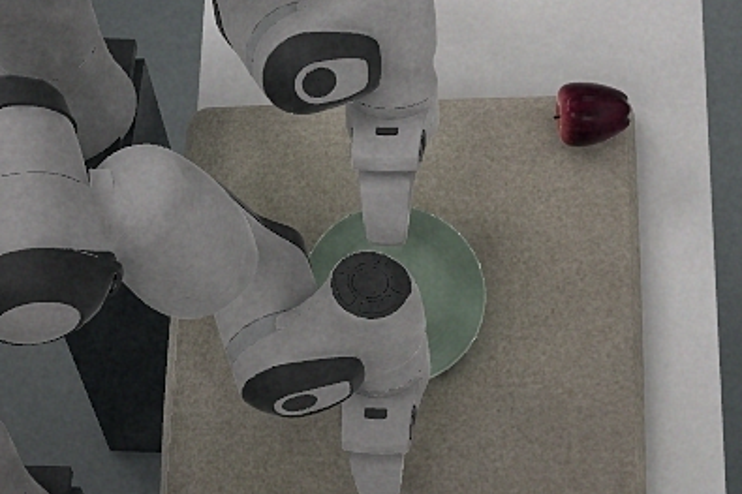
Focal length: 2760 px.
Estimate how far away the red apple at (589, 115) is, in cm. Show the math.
Real size ~ 7.6 cm
Endpoints: (556, 115), (629, 115)
Apparent size = 629 - 556 = 73 px
Depth = focal length * real size / apparent size = 2760 * 7.6 / 73 = 287.3 cm
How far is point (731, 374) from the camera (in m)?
3.557
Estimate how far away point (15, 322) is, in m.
2.078
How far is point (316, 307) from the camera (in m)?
2.420
